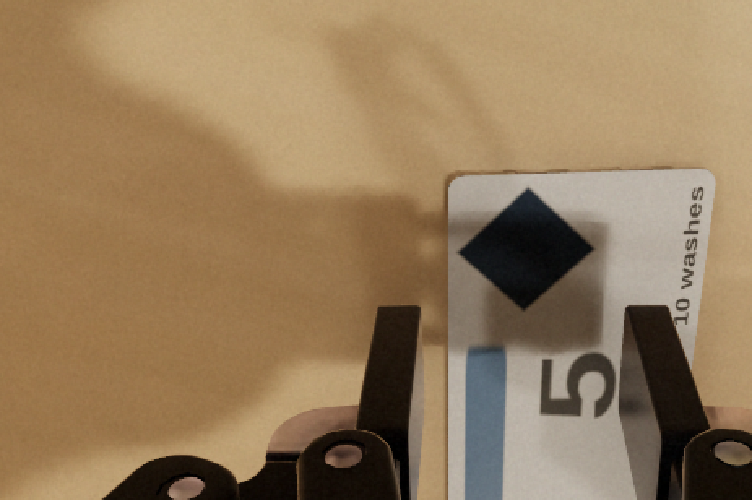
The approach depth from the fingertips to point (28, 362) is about 0.9in.
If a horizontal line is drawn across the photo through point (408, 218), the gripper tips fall below it.
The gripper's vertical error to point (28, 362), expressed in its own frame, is 0.6in down.
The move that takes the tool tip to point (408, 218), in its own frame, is 0.8in to the left, 0.6in up and 1.0in forward.
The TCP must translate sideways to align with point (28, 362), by 3.8in to the left.
